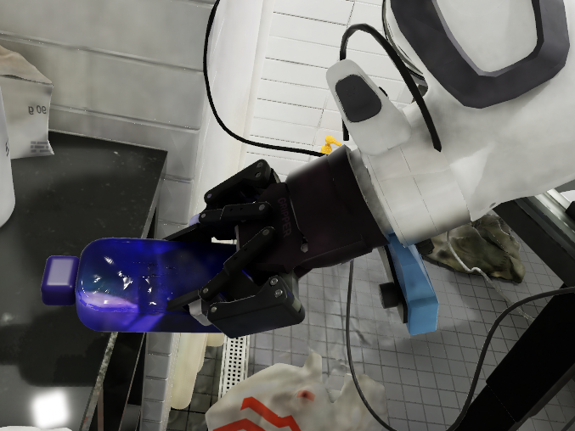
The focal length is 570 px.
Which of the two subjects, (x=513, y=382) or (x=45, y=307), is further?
(x=513, y=382)

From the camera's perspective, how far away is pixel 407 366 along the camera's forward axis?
5.354 feet

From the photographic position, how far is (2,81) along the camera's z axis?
1.765ft

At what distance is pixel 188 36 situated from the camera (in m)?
0.556

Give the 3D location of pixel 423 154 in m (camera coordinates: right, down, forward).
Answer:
(0.081, -0.036, 0.340)

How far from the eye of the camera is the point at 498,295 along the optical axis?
6.295 ft

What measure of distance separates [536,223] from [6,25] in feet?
2.115

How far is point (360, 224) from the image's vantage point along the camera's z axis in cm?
36.1

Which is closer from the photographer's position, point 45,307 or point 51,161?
point 45,307

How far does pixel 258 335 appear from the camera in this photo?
1.601m

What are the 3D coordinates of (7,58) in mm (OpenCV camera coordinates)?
(-277, -156, 541)

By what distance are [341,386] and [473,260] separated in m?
0.690

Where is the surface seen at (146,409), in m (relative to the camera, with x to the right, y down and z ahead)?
(-0.259, 0.355, 1.044)

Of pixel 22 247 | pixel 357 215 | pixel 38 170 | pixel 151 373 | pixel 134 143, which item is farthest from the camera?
pixel 151 373

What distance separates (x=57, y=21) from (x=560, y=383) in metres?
0.819

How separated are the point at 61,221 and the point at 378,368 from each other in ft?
4.070

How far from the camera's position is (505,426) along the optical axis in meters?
0.931

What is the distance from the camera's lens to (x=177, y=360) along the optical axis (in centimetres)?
119.5

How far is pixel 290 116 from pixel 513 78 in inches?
63.02

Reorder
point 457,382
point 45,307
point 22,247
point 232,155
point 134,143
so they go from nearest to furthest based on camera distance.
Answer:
point 45,307 → point 22,247 → point 134,143 → point 232,155 → point 457,382

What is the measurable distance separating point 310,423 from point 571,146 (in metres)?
0.929

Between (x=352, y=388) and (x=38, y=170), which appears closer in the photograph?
(x=38, y=170)

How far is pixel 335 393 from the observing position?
1141mm
